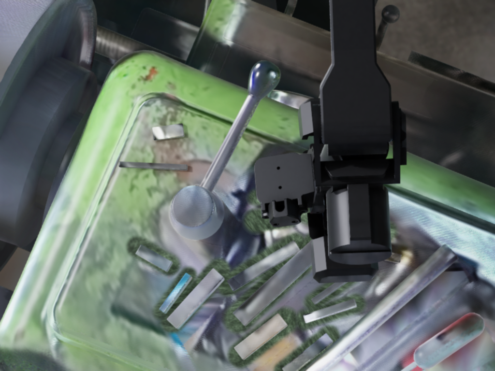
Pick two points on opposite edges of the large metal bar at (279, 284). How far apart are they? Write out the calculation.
True size ≈ 2.0 cm
Edge pixels: (272, 276), (284, 289)
Apparent size = √((284 - 272)² + (289 - 276)²) = 18 px
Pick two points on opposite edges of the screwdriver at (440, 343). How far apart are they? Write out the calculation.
True size ≈ 2.5 cm
Edge pixels: (435, 335), (449, 355)
Apparent size = √((449 - 435)² + (355 - 335)²) = 24 px
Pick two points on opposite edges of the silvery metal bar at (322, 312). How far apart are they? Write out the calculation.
True size ≈ 5.6 cm
Edge pixels: (304, 319), (355, 302)
Apparent size = √((355 - 304)² + (319 - 302)²) = 54 px
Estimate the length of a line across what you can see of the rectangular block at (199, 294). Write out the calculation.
True size ≈ 7.2 cm
Edge pixels: (172, 324), (219, 273)
Apparent size = √((219 - 172)² + (324 - 273)²) = 69 px
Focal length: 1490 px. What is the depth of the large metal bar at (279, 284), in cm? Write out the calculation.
Distance = focal length · true size / apparent size = 1490 · 2.0 / 18 = 165.6 cm
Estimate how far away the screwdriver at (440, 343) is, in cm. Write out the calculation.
Distance = focal length · true size / apparent size = 1490 · 2.5 / 24 = 155.2 cm
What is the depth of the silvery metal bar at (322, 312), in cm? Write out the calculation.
Distance = focal length · true size / apparent size = 1490 · 5.6 / 54 = 154.5 cm
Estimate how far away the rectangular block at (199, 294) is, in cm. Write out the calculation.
Distance = focal length · true size / apparent size = 1490 · 7.2 / 69 = 155.5 cm
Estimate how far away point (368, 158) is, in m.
1.357
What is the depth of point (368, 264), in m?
1.434
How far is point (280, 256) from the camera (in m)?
1.566
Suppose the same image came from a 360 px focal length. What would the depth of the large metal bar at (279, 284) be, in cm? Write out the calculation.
Distance = focal length · true size / apparent size = 360 · 2.0 / 18 = 40.0 cm
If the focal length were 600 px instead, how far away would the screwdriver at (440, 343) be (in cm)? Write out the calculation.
Distance = focal length · true size / apparent size = 600 · 2.5 / 24 = 62.5 cm
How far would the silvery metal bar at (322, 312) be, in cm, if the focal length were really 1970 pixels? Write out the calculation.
Distance = focal length · true size / apparent size = 1970 · 5.6 / 54 = 204.3 cm
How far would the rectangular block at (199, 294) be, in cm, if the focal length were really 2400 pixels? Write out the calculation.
Distance = focal length · true size / apparent size = 2400 · 7.2 / 69 = 250.4 cm
